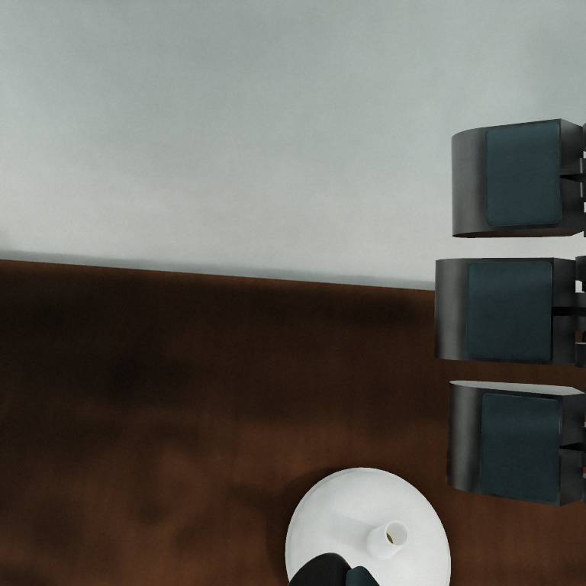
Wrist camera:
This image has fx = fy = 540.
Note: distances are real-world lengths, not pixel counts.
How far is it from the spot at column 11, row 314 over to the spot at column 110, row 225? 83 mm
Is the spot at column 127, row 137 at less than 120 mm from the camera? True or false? false
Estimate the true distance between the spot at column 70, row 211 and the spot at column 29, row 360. 93 mm
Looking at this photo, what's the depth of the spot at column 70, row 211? 328 mm
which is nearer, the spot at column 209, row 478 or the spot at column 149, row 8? the spot at column 149, row 8
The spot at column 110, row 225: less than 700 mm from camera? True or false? true
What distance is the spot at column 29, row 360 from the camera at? 322 mm
